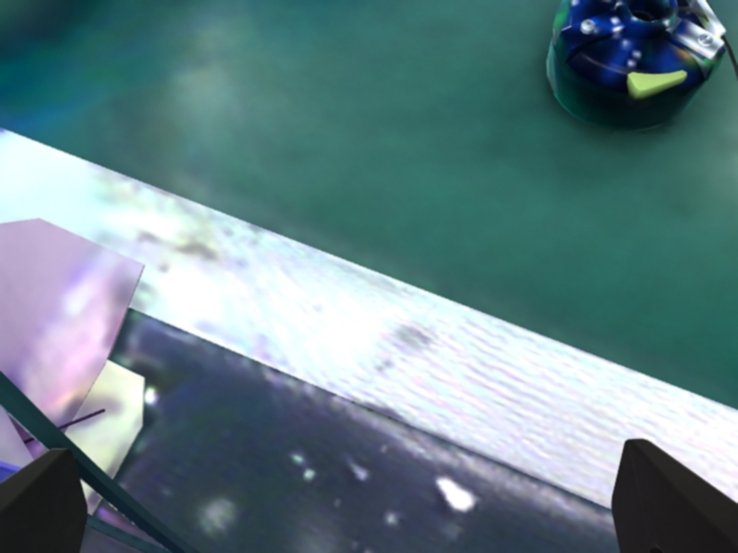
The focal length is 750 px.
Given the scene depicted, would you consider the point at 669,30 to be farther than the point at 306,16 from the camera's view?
No

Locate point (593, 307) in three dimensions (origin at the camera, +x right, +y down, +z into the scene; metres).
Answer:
(0.085, 0.012, 0.282)

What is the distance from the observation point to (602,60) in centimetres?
27.9

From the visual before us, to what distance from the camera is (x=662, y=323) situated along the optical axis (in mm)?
279

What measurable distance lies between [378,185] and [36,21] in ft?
0.592

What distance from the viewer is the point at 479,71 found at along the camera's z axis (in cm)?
32.5

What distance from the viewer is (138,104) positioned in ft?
1.065

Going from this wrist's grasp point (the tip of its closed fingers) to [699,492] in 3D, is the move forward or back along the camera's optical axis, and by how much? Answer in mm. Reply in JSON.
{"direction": "back", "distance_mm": 23}

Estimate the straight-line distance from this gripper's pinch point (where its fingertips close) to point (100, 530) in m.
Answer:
0.175

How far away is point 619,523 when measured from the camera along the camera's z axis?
0.110m

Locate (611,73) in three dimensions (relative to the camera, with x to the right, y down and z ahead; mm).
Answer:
(91, -76, 279)

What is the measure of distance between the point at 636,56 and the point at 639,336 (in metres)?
0.104

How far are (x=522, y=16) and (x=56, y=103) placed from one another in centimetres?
21.0

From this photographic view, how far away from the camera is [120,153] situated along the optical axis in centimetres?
31.6

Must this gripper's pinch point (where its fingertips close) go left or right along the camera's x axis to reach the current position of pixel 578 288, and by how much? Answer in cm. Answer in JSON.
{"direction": "right", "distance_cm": 8.4}

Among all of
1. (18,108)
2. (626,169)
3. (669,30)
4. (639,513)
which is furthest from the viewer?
(18,108)

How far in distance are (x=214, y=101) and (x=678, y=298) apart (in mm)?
207

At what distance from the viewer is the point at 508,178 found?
0.999 feet

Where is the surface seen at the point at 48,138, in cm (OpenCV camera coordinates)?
(-13.7, -5.9, 32.0)

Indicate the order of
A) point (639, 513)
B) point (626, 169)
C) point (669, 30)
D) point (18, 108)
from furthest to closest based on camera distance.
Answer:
point (18, 108), point (626, 169), point (669, 30), point (639, 513)

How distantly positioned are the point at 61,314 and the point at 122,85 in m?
0.108

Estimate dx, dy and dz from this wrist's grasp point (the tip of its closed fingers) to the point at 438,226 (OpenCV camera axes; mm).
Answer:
(31, -50, 186)

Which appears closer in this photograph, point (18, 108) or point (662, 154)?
point (662, 154)

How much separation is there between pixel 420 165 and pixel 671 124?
0.349 ft

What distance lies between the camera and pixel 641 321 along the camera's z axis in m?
0.280

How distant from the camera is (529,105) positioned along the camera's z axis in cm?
31.7

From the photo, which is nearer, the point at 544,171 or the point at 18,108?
the point at 544,171
